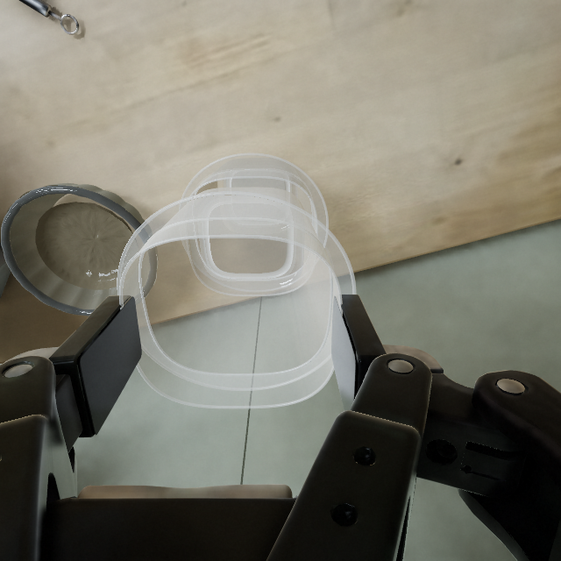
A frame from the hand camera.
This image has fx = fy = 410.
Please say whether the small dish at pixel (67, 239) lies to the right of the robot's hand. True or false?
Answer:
False
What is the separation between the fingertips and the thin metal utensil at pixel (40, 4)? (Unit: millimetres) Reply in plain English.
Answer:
Distance from the fingertips to the thin metal utensil at pixel (40, 4): 186 millimeters.
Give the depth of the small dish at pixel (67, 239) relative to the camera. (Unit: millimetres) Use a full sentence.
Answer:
In this image, the depth of the small dish at pixel (67, 239) is roughly 258 millimeters.
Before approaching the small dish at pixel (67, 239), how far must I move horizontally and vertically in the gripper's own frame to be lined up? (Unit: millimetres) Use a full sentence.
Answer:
The in-plane displacement from the gripper axis to the small dish at pixel (67, 239) amounts to 120 millimeters to the left and 11 millimeters down.
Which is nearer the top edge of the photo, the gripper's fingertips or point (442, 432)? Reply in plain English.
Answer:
The gripper's fingertips are closer to the top edge than point (442, 432).
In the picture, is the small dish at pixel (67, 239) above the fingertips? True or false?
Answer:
True.
